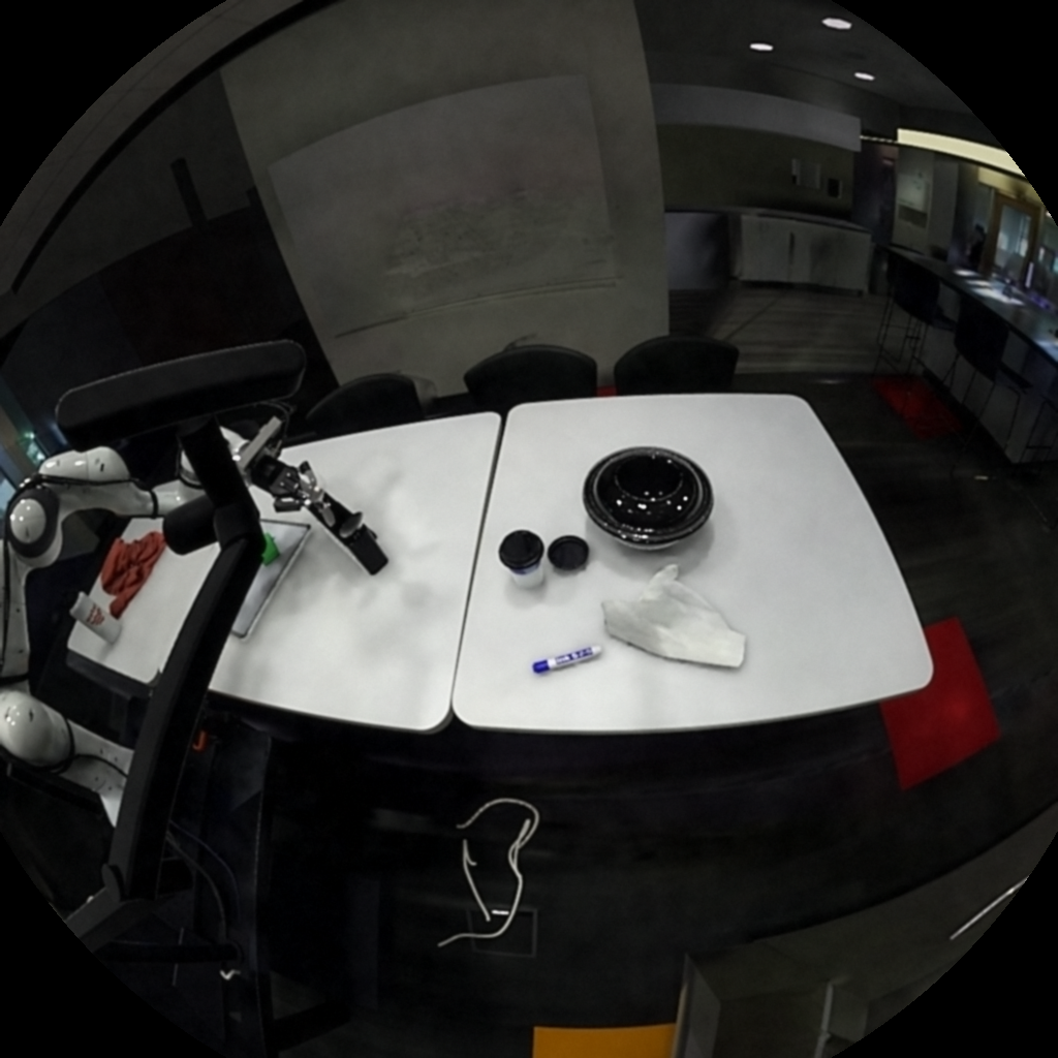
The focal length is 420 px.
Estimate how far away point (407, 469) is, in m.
1.113
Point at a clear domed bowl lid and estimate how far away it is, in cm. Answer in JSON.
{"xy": [622, 504], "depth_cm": 73.0}
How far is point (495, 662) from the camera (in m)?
0.704
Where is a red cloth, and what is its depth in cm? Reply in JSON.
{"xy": [124, 584], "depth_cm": 105.4}
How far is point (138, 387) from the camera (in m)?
0.157
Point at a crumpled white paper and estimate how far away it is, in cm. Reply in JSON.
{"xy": [661, 616], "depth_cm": 67.2}
